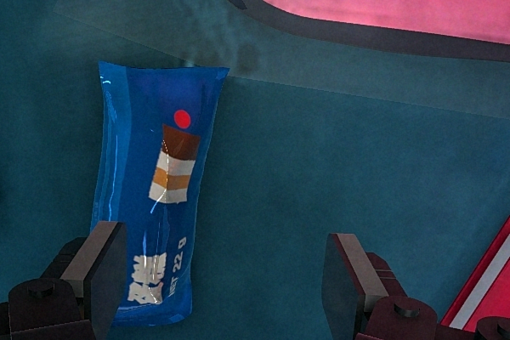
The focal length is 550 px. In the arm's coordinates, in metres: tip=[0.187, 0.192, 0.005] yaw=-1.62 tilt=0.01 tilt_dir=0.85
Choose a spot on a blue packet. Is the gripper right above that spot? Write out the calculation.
Blue packet: at (167, 173)
Where the gripper would land: (231, 171)
Offset right in the picture ≈ -0.022 m
Offset up in the picture ≈ 0.013 m
Picture right, in the arm's axes = (cos(yaw), sin(yaw)) = (cos(-1.62), sin(-1.62)) = (-0.049, -0.999)
Picture up, in the arm's axes = (-sin(yaw), cos(yaw)) = (0.999, -0.049)
Move = offset right × picture right + offset up × picture up = -0.022 × (-0.049, -0.999) + 0.013 × (0.999, -0.049) = (0.014, 0.021) m
Target = tip + move = (0.187, 0.192) + (0.014, 0.021) = (0.201, 0.213) m
Distance to move = √(0.014² + 0.021²) = 0.025 m
Lined up (within 0.02 m)? 0.025 ≥ 0.02, so no
